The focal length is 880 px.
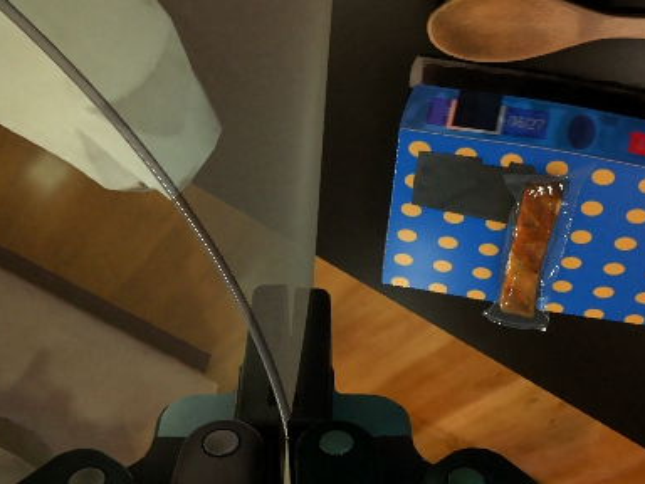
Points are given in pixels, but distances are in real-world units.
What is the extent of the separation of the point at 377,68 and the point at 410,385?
1630mm

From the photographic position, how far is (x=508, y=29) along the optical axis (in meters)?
0.51

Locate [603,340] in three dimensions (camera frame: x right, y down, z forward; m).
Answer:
(0.224, 0.078, 0.699)

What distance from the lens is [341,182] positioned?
62.5cm

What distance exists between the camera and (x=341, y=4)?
52.1 cm

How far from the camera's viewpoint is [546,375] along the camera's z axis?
745mm

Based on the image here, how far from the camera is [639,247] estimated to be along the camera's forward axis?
22.14 inches

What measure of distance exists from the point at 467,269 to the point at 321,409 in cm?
48.5

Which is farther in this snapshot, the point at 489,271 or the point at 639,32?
the point at 489,271

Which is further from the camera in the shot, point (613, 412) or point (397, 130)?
point (613, 412)

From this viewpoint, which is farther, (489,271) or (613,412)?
(613,412)

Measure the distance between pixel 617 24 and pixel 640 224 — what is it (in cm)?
13.0

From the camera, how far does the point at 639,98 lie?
52.7 centimetres

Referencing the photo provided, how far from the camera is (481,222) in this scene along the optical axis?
1.876 ft

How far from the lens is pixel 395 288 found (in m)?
0.70

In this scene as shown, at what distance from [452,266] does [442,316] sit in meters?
0.11

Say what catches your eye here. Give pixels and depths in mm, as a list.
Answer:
- wooden spoon (514, 29): 506 mm

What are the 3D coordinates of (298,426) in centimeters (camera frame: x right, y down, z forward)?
(-0.4, 2.8, 13.3)
